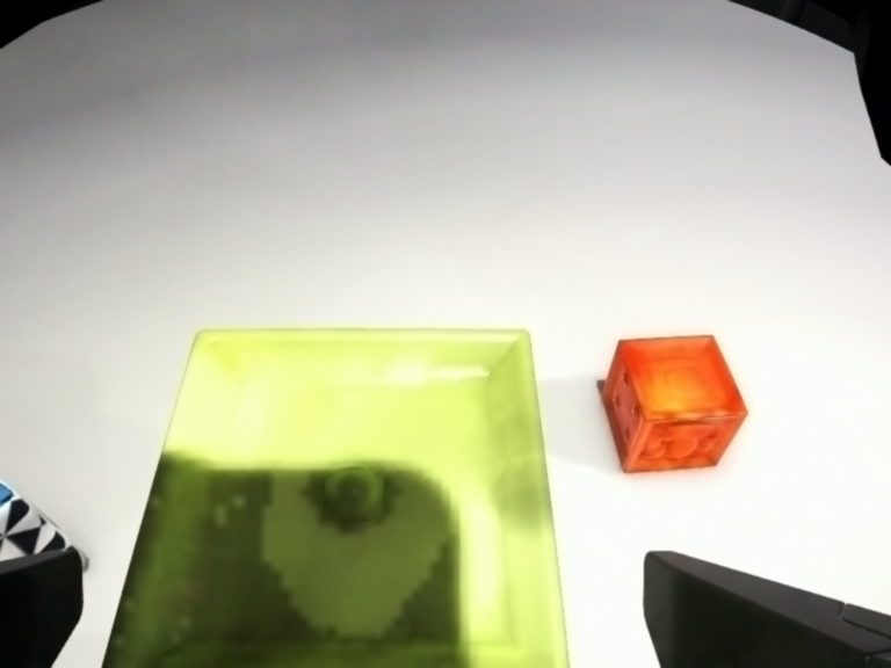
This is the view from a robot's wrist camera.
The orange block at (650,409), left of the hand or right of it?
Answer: right
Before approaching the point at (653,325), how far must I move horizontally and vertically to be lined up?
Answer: right 14.8 cm / up 2.1 cm
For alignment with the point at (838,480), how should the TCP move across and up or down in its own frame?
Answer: right 22.8 cm / down 6.0 cm
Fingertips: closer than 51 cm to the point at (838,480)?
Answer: yes
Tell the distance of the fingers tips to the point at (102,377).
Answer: 38.6 cm
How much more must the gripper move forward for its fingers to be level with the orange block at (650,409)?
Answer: 25.3 cm
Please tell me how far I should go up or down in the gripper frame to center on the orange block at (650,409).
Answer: down 1.5 cm
